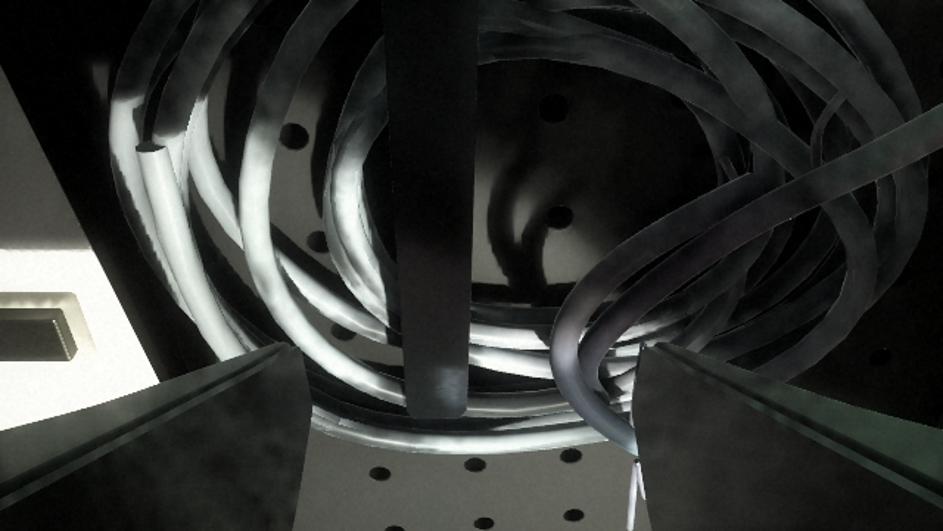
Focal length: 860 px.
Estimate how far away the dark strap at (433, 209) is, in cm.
13.1
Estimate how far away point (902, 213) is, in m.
0.163
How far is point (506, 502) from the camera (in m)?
0.238
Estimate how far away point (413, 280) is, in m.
0.148
